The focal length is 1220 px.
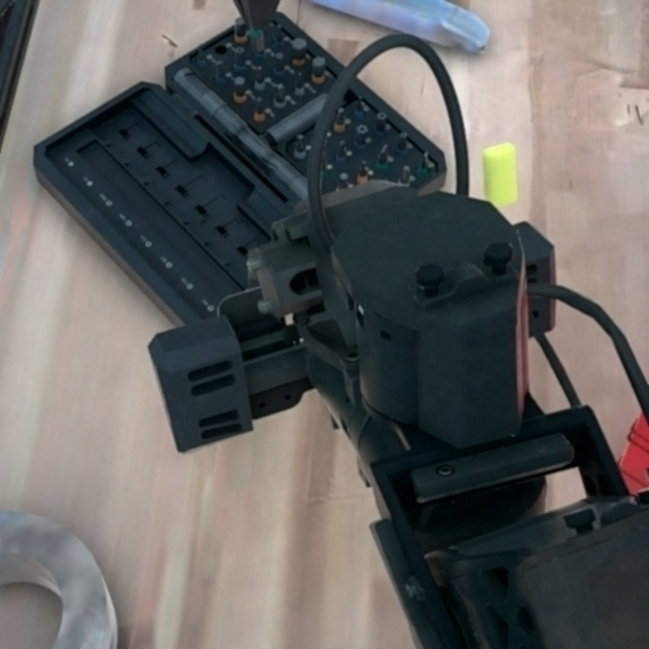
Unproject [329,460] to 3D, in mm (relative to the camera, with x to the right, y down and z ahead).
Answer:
(2, 69, 612)

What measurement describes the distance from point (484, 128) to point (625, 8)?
14.1cm

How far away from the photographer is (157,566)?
22.84 inches

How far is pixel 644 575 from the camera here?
267 millimetres

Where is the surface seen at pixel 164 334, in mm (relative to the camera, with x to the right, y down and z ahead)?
(-66, 4, 506)

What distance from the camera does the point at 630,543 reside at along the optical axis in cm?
27.0

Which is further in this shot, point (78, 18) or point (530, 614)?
point (78, 18)

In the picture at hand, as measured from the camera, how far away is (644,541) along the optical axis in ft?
0.86

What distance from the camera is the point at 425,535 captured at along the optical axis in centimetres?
42.9

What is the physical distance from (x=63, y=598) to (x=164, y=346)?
0.410 feet

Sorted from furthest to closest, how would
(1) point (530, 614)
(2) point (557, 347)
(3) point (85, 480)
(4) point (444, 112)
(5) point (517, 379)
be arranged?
(4) point (444, 112) > (2) point (557, 347) > (3) point (85, 480) > (5) point (517, 379) > (1) point (530, 614)

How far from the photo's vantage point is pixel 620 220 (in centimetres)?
69.5

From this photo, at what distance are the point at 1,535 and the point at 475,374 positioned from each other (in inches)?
10.39

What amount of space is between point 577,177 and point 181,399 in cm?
31.4

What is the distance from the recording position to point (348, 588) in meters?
0.58

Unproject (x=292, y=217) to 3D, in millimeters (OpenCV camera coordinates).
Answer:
(-12, -41, 470)

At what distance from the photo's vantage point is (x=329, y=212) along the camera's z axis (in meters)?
0.46

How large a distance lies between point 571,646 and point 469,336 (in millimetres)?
96

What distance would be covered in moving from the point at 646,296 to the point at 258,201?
0.22 m

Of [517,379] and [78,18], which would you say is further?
[78,18]

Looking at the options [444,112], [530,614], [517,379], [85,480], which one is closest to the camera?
[530,614]

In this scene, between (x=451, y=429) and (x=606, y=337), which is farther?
(x=606, y=337)

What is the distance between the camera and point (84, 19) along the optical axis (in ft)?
2.49
